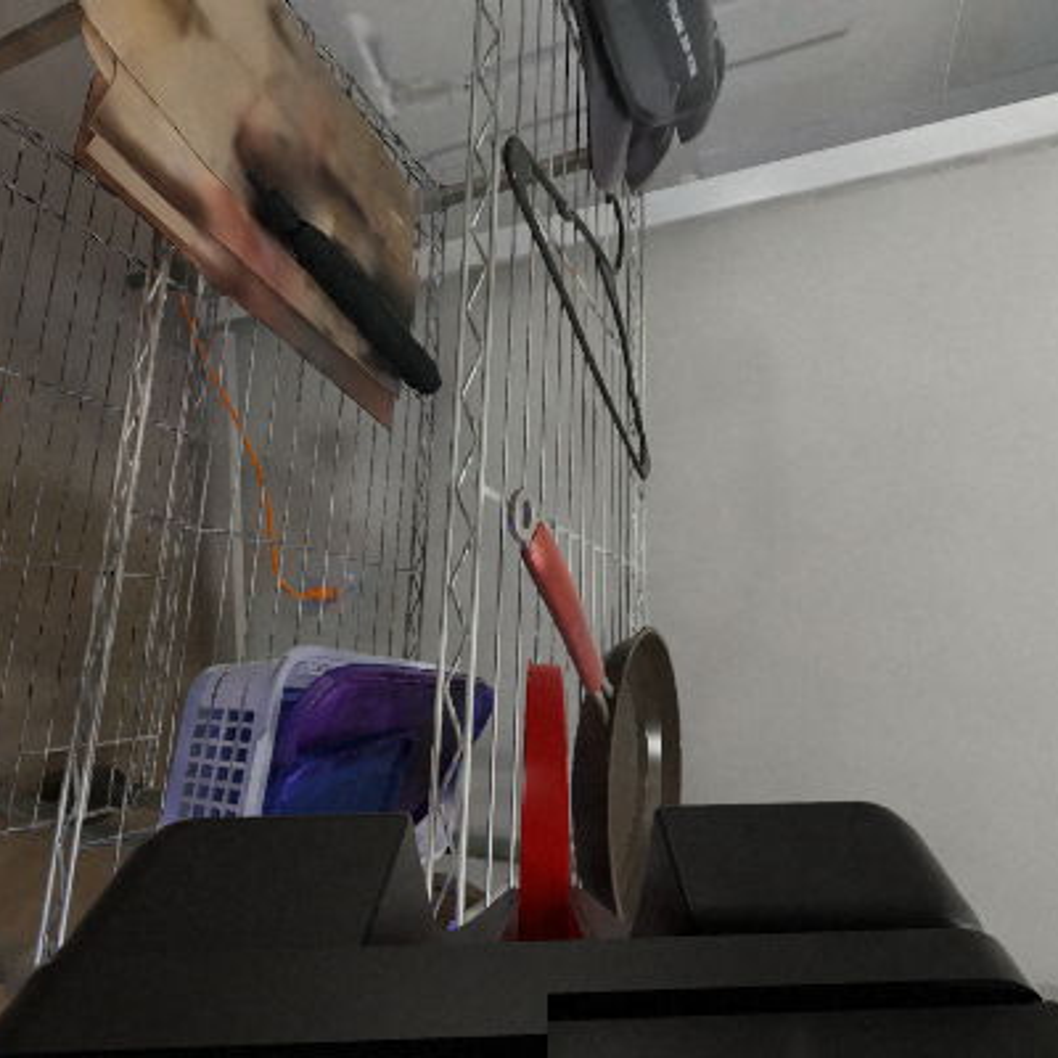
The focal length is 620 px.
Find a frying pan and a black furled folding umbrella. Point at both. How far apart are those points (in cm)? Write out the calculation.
Frying pan: at (633, 712), depth ≈ 63.4 cm
Black furled folding umbrella: at (398, 347), depth ≈ 72.6 cm
Gap in the image plane ≈ 47.7 cm
Depth gap = 72.6 - 63.4 = 9.2 cm
Straight-line distance = √(gap in the image plane² + depth gap²) = √(47.7² + 9.2²) = 48.6 cm
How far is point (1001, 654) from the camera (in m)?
0.835
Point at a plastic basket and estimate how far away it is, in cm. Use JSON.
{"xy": [257, 694], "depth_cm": 47.4}
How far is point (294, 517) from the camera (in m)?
1.256
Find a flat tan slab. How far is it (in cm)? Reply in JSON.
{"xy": [347, 144], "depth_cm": 72.2}
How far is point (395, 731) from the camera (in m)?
0.558
